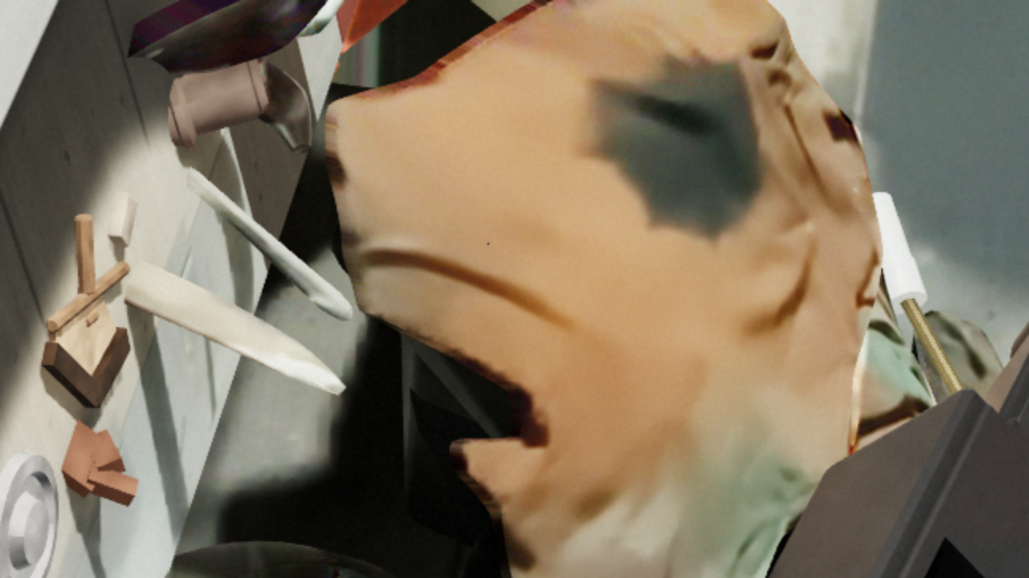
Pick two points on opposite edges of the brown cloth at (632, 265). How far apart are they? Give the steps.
Real size: about 26.2 cm
Endpoints: (504, 17), (776, 545)
Apparent size = sqrt((776 - 504)^2 + (545 - 17)^2) = 594 px
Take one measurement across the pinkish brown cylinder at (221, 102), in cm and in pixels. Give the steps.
Real size: about 5.6 cm
Endpoints: (170, 100), (309, 107)
Apparent size = sqrt((309 - 170)^2 + (107 - 100)^2) = 139 px
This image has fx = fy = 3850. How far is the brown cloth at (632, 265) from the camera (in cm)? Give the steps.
Depth = focal length * real size / apparent size = 3850 * 26.2 / 594 = 169.8 cm
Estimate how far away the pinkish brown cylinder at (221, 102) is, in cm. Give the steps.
Depth = focal length * real size / apparent size = 3850 * 5.6 / 139 = 155.1 cm
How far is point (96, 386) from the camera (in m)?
1.49
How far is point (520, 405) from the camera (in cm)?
161.6
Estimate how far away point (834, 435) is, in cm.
172.8
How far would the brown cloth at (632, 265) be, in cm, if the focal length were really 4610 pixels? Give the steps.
Depth = focal length * real size / apparent size = 4610 * 26.2 / 594 = 203.3 cm
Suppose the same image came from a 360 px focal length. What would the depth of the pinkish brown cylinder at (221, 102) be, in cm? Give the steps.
Depth = focal length * real size / apparent size = 360 * 5.6 / 139 = 14.5 cm
